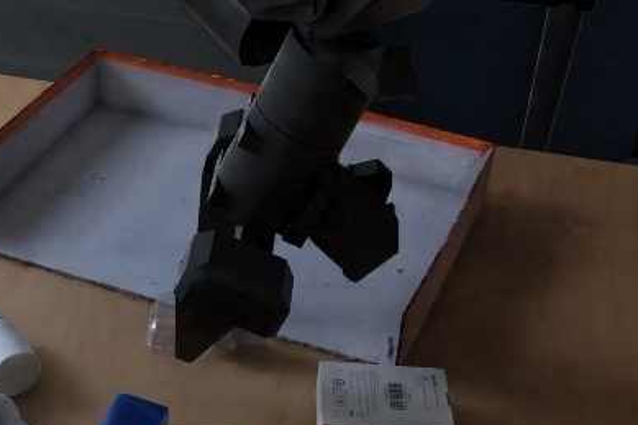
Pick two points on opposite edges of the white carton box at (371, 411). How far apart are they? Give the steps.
True size ≈ 7.8 cm
Endpoints: (316, 408), (452, 417)
Size in pixels = √((452 - 316)² + (417 - 408)²) = 136 px
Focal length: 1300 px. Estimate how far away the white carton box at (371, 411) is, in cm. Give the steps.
Distance = focal length × true size / size in pixels = 1300 × 7.8 / 136 = 74.6 cm
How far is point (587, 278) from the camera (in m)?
0.904
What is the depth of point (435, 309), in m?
0.874
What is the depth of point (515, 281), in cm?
90.0
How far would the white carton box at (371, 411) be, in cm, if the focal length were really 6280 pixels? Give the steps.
Distance = focal length × true size / size in pixels = 6280 × 7.8 / 136 = 360.2 cm
